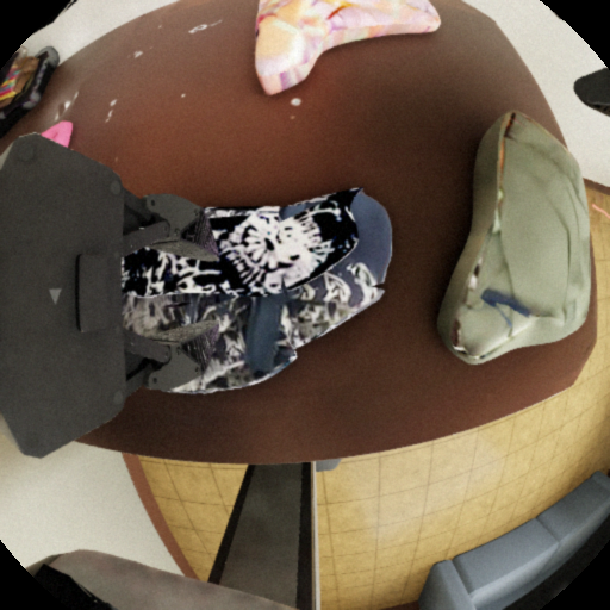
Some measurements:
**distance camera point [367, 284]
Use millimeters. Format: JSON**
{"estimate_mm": 223}

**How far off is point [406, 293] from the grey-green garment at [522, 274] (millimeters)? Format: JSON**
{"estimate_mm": 115}

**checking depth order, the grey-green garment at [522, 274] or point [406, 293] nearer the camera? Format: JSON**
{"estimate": "grey-green garment at [522, 274]"}

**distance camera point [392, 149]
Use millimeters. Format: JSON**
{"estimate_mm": 237}

